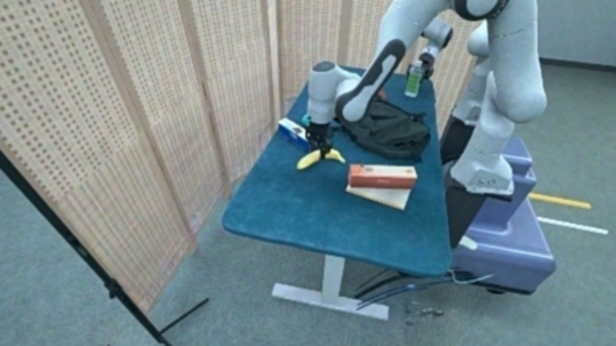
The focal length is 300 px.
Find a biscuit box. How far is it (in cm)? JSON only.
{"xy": [383, 173], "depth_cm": 101.7}
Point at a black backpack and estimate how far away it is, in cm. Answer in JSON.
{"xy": [382, 125], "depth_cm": 128.6}
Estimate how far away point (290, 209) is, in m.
0.986
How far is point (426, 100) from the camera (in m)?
1.594
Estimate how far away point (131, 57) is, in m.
1.050
